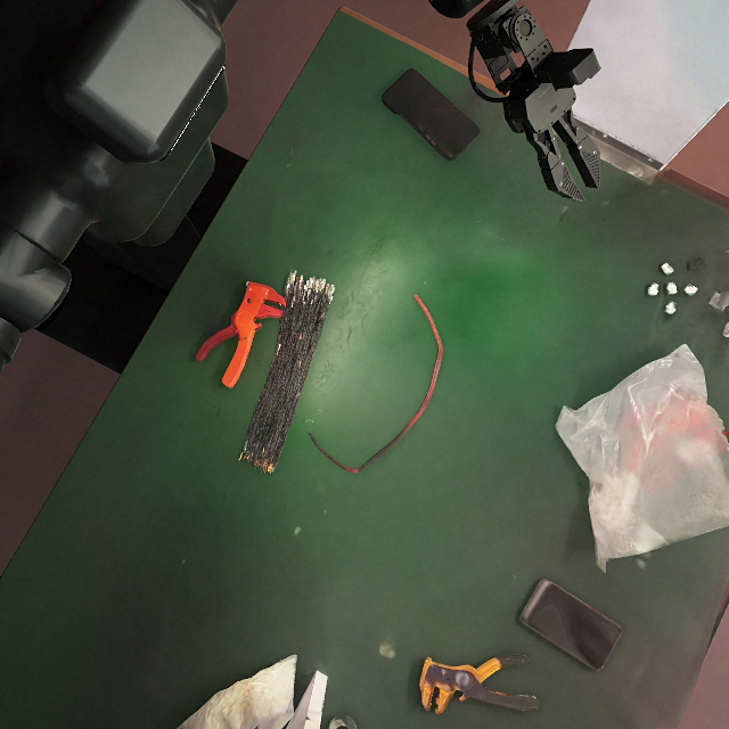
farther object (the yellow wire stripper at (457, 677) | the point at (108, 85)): The yellow wire stripper at (457, 677).
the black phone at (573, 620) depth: 109.1cm.
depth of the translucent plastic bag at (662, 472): 108.2cm.
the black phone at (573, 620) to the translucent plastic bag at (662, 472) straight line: 26.0cm.
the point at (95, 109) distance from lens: 61.1cm.
